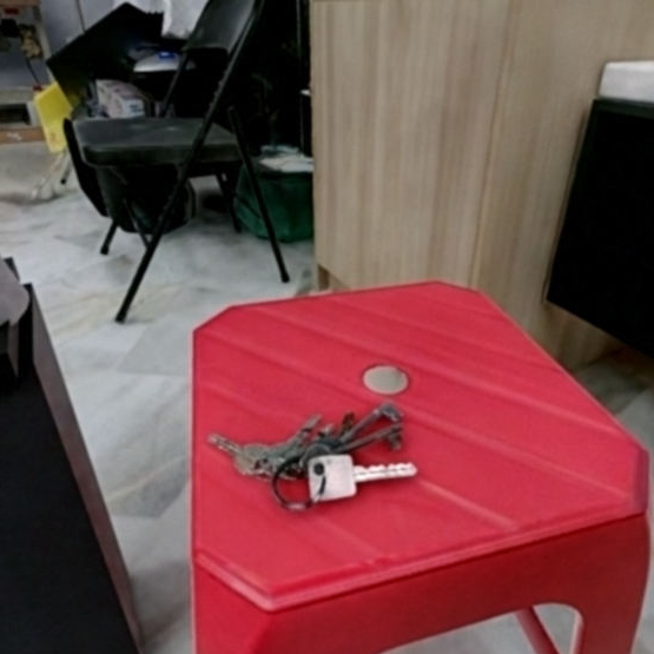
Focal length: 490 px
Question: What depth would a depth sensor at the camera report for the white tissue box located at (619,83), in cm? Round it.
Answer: Approx. 66 cm.

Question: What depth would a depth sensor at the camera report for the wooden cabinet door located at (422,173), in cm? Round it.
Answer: Approx. 83 cm.

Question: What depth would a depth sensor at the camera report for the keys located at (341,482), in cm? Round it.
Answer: Approx. 27 cm.

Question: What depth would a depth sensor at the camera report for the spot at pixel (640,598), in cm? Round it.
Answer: Approx. 31 cm.

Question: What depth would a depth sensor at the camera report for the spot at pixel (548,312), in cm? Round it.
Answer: Approx. 92 cm.

